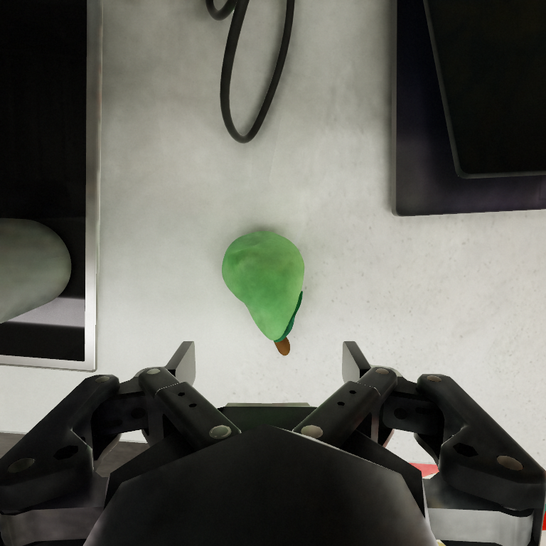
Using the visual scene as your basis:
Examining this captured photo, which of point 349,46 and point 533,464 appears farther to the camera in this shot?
point 349,46

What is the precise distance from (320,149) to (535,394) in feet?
0.962

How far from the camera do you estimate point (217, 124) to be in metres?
0.278

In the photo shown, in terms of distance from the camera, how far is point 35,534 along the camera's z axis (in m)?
0.087

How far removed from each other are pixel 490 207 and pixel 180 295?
26.3 cm

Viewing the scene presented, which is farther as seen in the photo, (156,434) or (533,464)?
(156,434)

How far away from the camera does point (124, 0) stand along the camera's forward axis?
26.4 centimetres

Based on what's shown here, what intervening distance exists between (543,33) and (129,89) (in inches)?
11.02

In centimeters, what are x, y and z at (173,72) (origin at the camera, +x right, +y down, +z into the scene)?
(-7.8, -15.7, 27.2)

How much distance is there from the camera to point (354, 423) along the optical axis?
10.5 cm

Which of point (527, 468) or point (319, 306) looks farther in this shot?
point (319, 306)

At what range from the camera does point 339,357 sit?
30.8 cm

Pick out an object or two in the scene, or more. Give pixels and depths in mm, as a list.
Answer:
- black cable [231,51]: 187 mm
- pear plush toy [253,263]: 228 mm

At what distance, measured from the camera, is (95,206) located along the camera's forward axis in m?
0.282

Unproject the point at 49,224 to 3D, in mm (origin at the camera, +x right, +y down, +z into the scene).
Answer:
(-183, -40, 284)

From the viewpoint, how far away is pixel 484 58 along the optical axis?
196 millimetres

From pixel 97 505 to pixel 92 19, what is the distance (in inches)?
12.54

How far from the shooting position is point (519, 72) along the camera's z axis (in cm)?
19.4
